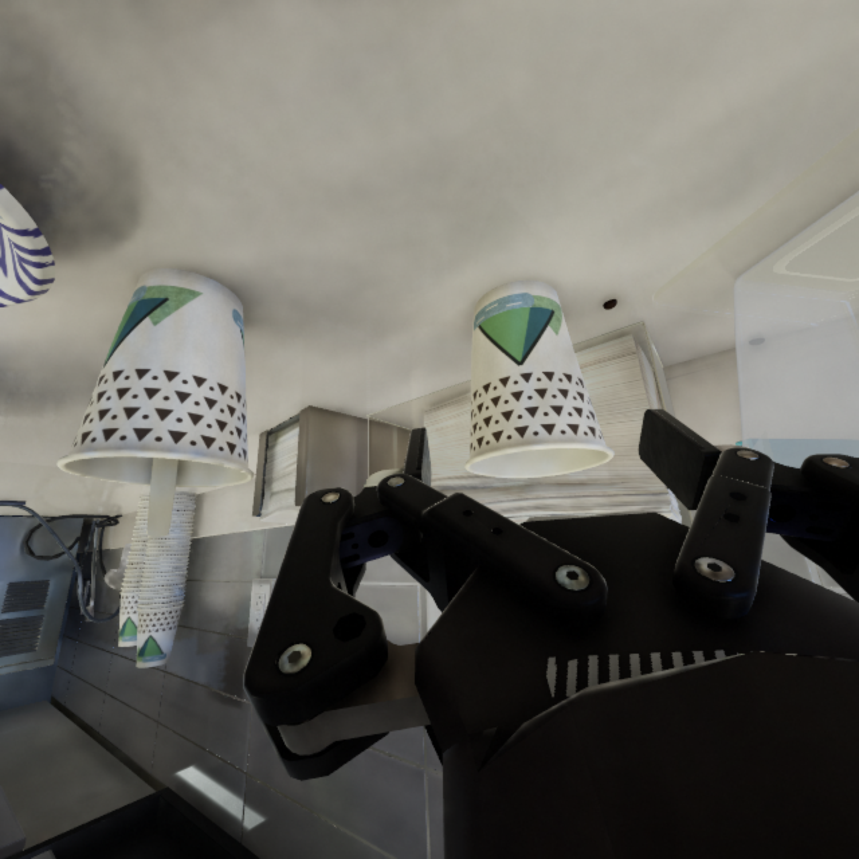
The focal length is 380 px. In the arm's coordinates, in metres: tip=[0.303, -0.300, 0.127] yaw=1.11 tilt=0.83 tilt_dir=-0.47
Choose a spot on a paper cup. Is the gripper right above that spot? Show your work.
Paper cup: at (512, 367)
Where the gripper would land: (500, 224)
Gap right in the image: about 0.005 m
Gap up in the image: about -0.041 m
Image right, in the arm's axes = (cos(yaw), sin(yaw)) = (cos(1.11), sin(1.11)) = (0.445, 0.896)
Image up, in the arm's axes = (-sin(yaw), cos(yaw)) = (-0.896, 0.445)
Move = gap right * image right + gap up * image up = 0.005 * (0.445, 0.896) + (-0.041) * (-0.896, 0.445) = (0.039, -0.014) m
Target = tip + move = (0.303, -0.300) + (0.039, -0.014) = (0.342, -0.314) m
Distance to move = sqrt(0.039^2 + (-0.014)^2) = 0.041 m
Lined up (within 0.02 m)? 0.041 >= 0.02, so no
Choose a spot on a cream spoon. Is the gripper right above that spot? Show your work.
Cream spoon: at (160, 510)
Where the gripper would land: (500, 224)
Gap right in the image: about -0.218 m
Gap up in the image: about -0.067 m
Image right, in the arm's axes = (cos(yaw), sin(yaw)) = (cos(1.11), sin(1.11)) = (0.445, 0.896)
Image up, in the arm's axes = (-sin(yaw), cos(yaw)) = (-0.896, 0.445)
Move = gap right * image right + gap up * image up = -0.218 * (0.445, 0.896) + (-0.067) * (-0.896, 0.445) = (-0.037, -0.225) m
Target = tip + move = (0.303, -0.300) + (-0.037, -0.225) = (0.266, -0.525) m
Distance to move = sqrt((-0.037)^2 + (-0.225)^2) = 0.228 m
Lined up (within 0.02 m)? 0.228 >= 0.02, so no
